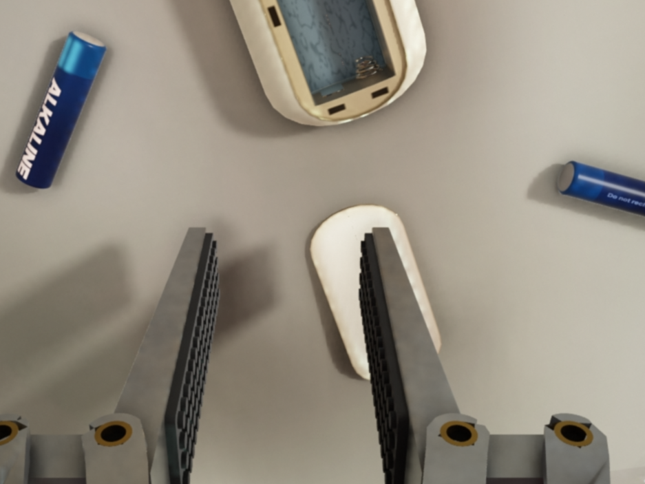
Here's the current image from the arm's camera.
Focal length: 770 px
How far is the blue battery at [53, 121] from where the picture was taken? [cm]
20.2 centimeters
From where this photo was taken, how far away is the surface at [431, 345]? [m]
0.155 meters
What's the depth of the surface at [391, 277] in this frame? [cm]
17.8 centimeters
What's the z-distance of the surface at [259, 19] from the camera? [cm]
18.9 centimeters
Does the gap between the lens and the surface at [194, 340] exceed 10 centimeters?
Yes
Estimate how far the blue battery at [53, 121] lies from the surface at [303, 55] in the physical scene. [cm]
6.9 centimeters
